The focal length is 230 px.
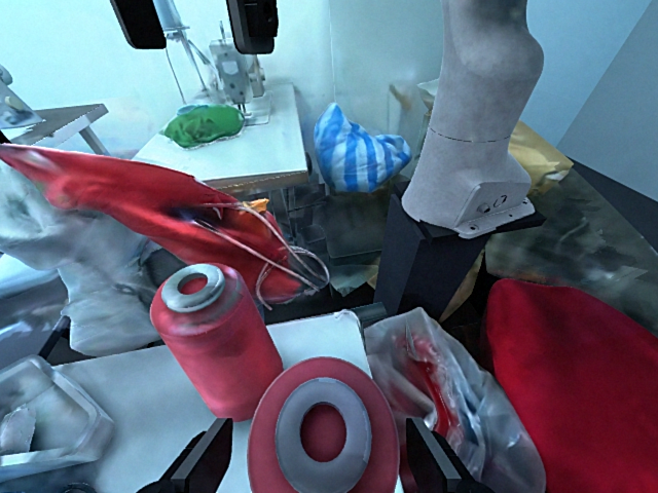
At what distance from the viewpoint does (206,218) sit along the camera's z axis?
303 millimetres

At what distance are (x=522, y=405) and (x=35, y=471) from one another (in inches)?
26.58

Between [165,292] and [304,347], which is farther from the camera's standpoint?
[304,347]

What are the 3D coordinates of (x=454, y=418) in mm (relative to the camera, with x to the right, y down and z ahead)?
(215, 296, 404)

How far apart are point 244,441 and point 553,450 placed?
1.654ft

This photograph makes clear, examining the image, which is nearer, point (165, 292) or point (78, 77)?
point (165, 292)

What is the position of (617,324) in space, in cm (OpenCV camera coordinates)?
(66.5, 18.0, 55.0)

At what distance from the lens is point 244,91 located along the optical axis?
85.6 centimetres

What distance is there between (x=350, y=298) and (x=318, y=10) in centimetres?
147.6

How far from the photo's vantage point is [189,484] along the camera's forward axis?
0.078 metres

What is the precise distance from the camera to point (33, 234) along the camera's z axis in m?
0.207

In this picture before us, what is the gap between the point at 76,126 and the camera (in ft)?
3.284

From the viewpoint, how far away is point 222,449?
0.339ft

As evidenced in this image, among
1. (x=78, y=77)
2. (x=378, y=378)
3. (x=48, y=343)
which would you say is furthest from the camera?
(x=78, y=77)

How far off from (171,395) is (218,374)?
14.9 centimetres

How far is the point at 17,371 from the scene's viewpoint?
235 mm

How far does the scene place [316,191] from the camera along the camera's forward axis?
183.4 cm
